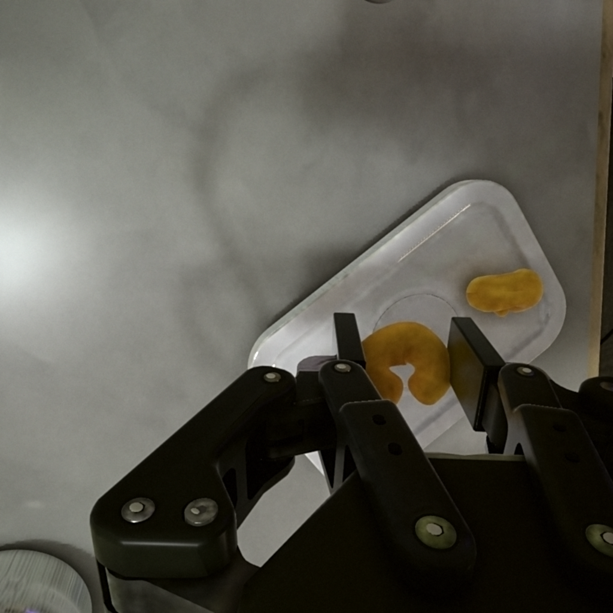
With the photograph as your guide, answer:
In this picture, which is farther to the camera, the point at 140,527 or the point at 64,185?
the point at 64,185

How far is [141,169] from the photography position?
22.4 cm

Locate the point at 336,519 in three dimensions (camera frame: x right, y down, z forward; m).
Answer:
(0.005, 0.036, 0.082)

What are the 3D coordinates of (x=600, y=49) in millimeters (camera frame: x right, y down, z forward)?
(160, -140, 262)

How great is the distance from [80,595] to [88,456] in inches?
2.93

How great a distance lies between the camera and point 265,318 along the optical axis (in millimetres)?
255

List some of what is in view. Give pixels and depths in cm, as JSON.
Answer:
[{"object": "puff", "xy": [378, 359], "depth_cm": 16.4}]

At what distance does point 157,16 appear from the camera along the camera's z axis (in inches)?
8.28

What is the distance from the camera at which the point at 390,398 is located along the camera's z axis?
0.160 meters

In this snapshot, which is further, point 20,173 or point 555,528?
point 20,173

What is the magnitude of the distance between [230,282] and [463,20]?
0.176 meters

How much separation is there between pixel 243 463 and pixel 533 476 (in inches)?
2.29

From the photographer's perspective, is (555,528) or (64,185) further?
(64,185)

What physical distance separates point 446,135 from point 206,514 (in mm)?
233

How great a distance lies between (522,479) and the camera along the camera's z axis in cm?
9.1

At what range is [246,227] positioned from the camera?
0.791 feet

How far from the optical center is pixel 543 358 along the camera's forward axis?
30.3 cm

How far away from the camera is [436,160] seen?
0.256 metres
